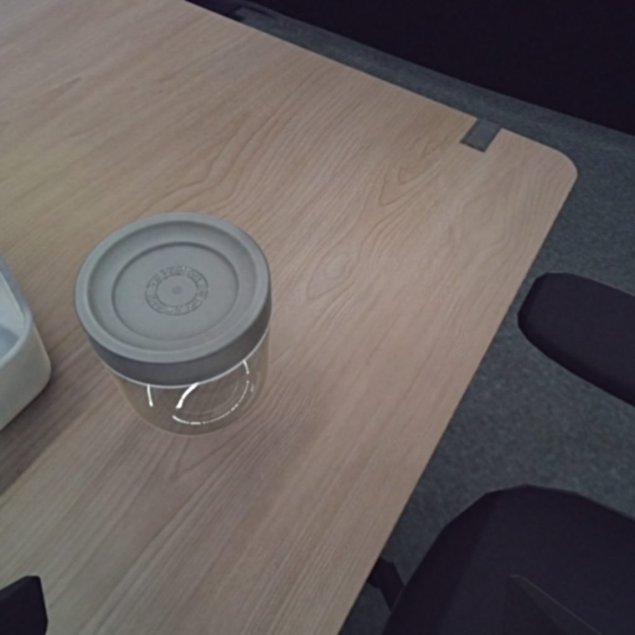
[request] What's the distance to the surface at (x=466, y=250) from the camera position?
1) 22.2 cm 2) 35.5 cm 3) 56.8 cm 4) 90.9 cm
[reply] 2
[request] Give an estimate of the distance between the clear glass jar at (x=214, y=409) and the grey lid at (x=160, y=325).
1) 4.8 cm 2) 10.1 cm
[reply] 1
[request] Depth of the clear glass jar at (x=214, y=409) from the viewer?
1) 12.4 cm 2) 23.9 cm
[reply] 2
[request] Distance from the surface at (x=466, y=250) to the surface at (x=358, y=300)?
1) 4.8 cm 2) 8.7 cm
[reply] 2
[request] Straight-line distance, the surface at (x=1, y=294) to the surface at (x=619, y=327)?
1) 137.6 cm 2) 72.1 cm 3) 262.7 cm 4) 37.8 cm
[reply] 4
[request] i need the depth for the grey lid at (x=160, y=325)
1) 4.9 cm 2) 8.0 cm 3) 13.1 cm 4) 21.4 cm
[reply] 4
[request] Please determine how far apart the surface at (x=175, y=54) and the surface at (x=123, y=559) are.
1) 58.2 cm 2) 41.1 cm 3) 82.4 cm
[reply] 2
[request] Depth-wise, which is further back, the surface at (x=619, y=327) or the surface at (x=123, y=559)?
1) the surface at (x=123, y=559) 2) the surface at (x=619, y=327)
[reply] 2
